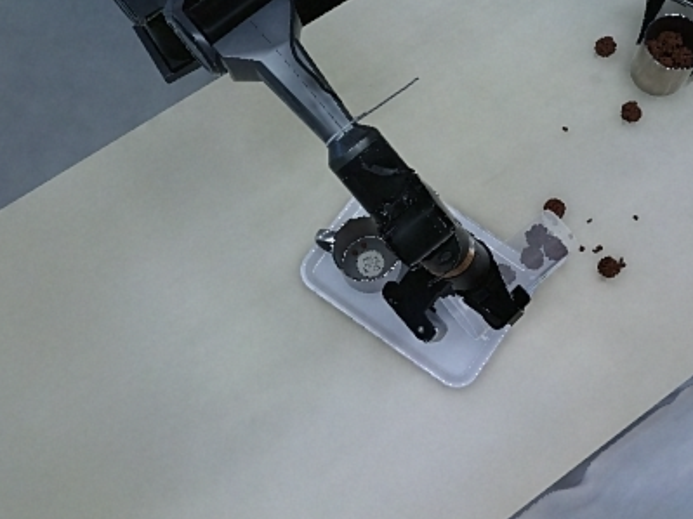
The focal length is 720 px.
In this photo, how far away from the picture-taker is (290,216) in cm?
97.6

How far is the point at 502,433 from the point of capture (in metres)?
0.876

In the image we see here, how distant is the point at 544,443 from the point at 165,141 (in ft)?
2.101

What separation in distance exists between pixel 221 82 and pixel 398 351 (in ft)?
1.493

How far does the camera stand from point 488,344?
89.7 cm

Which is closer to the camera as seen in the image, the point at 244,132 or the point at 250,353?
the point at 250,353

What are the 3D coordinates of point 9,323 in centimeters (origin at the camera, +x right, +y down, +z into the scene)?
(-42.6, 8.1, 97.7)

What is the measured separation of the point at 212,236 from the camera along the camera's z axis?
3.213 ft

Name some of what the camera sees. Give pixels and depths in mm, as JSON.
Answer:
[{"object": "steel mug", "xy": [648, 66], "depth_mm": 919}]

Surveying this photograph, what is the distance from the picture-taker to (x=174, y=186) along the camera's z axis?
3.291 ft

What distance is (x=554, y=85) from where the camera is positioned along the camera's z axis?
986 millimetres

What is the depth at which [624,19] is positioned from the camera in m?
1.002

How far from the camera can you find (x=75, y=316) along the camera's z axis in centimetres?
97.0

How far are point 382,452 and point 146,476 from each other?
0.286 m

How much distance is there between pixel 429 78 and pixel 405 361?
0.397 meters

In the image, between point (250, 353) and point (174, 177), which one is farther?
point (174, 177)

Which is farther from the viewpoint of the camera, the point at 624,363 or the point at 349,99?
the point at 349,99

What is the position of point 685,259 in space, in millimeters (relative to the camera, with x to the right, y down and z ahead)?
(442, 0, 906)
